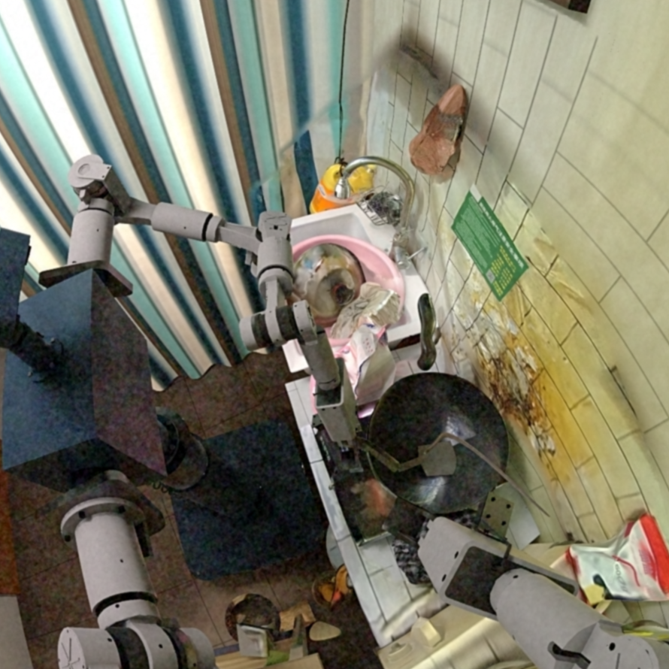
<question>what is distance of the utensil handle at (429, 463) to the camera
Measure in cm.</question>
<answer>83.3 cm</answer>
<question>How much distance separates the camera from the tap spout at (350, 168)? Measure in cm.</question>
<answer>95.3 cm</answer>
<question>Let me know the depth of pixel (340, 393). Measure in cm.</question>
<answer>59.9 cm</answer>
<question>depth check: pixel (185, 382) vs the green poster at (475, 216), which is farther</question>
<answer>pixel (185, 382)</answer>
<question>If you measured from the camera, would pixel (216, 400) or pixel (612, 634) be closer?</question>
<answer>pixel (612, 634)</answer>
